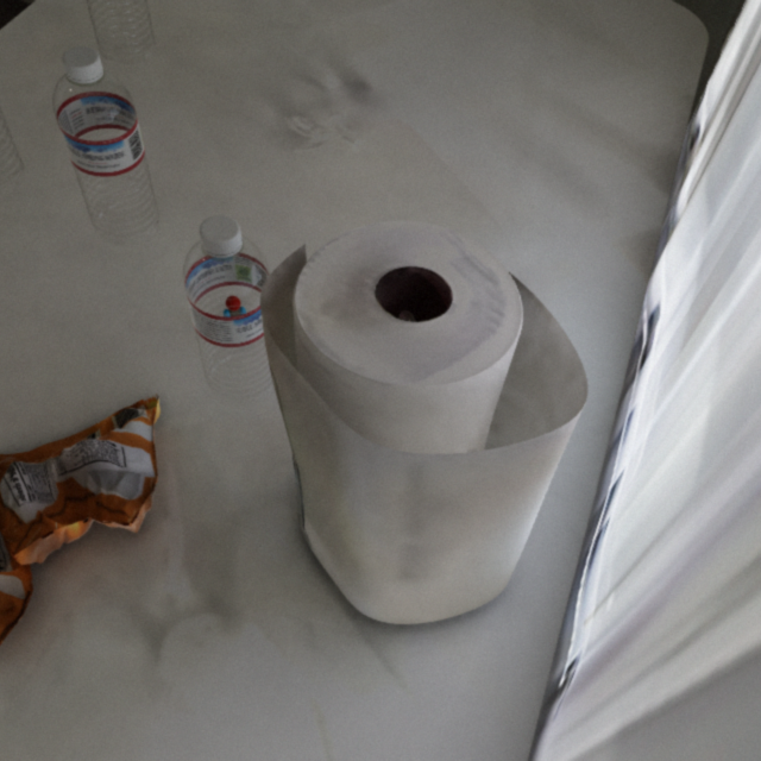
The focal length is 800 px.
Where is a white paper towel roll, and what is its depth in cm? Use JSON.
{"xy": [448, 400], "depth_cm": 42.7}
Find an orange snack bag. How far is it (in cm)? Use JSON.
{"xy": [81, 473], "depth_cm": 59.6}
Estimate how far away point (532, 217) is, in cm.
90.2
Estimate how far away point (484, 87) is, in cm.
101.6
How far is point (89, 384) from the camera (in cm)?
70.1
